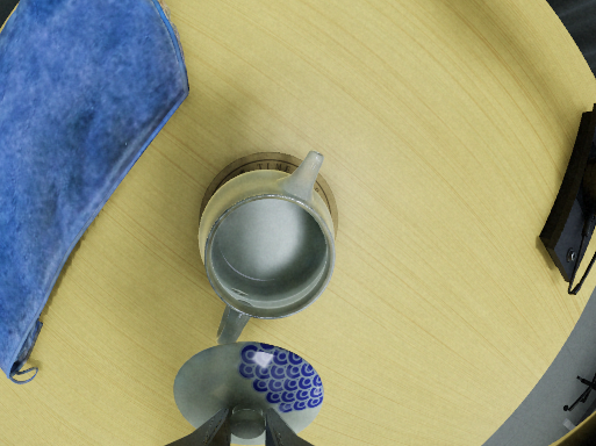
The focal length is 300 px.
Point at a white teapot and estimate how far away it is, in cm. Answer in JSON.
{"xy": [271, 247], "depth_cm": 20.0}
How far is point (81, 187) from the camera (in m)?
0.196
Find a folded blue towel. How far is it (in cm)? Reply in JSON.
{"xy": [34, 186], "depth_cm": 18.4}
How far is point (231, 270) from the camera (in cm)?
20.1
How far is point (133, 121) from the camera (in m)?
0.200
